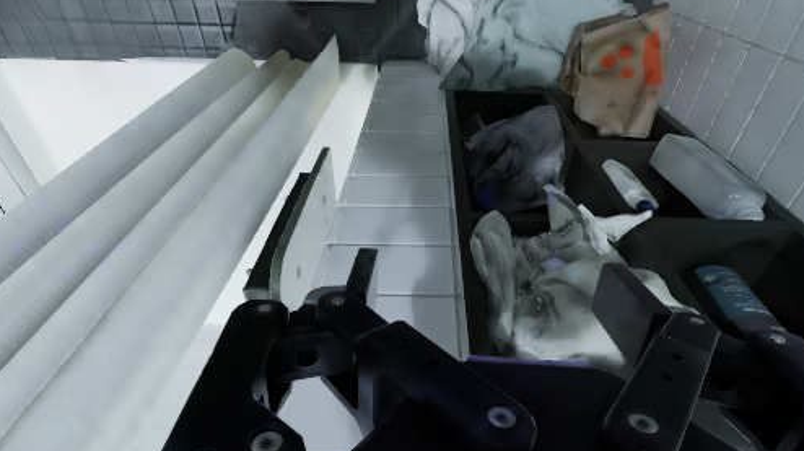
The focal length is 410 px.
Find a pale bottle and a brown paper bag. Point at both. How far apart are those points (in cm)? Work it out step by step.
Pale bottle: at (712, 176), depth ≈ 57.5 cm
Brown paper bag: at (632, 62), depth ≈ 72.5 cm
Difference in the image plane ≈ 23.4 cm
Depth difference = 72.5 − 57.5 = 15.0 cm
Total distance = √(difference in the image plane² + depth difference²) = √(23.4² + 15.0²) = 27.8 cm
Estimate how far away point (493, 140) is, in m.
0.685
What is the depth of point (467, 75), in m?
0.829
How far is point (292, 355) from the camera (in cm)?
11.1
